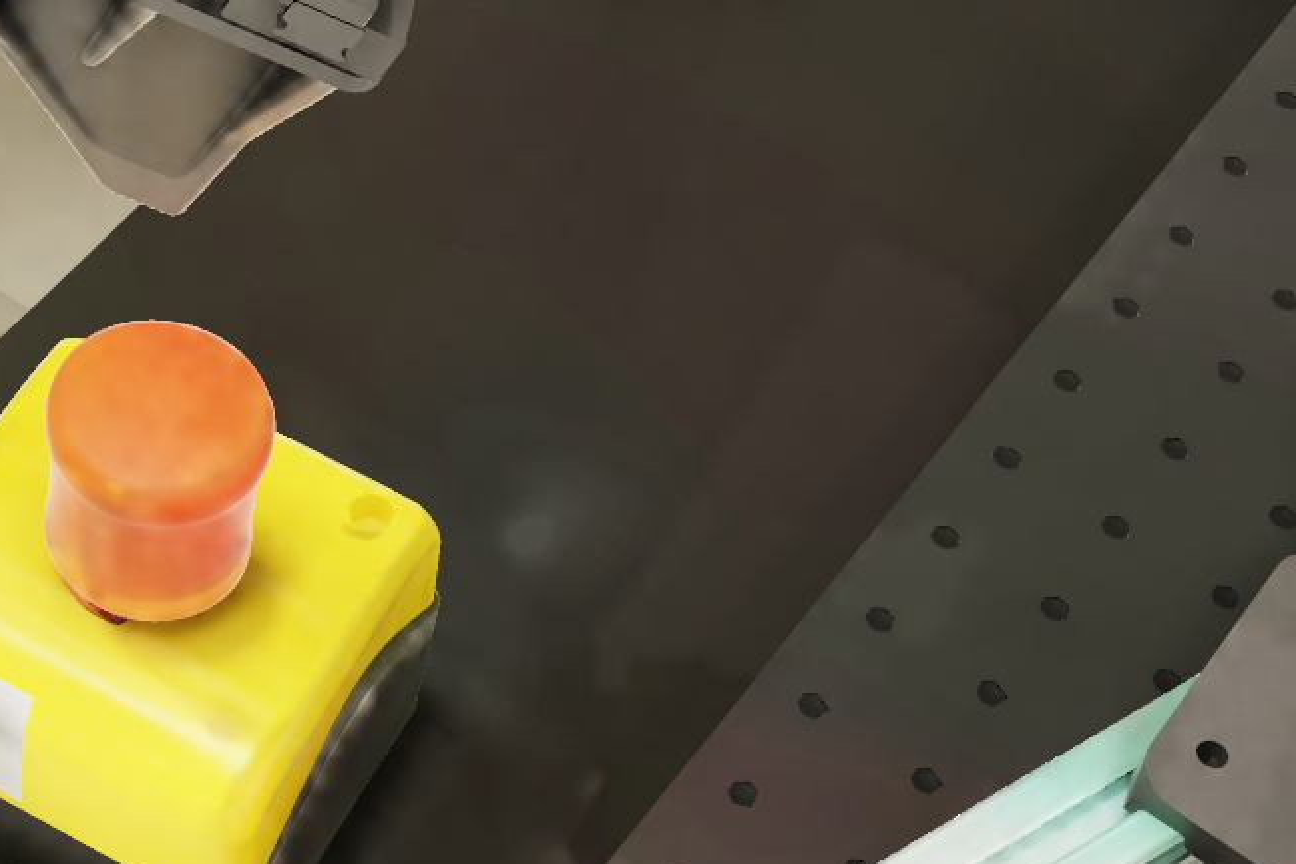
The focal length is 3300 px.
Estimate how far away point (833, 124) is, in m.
0.715
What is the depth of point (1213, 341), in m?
0.681
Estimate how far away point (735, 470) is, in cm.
66.3
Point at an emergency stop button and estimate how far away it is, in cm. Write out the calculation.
Pixel: (116, 488)
Edge pixels: (156, 620), (162, 320)
Apparent size = √((162 − 156)² + (620 − 320)²) = 300 px
Real size ≈ 5.0 cm
Depth = focal length × real size ÷ apparent size = 3300 × 5.0 ÷ 300 = 55.0 cm
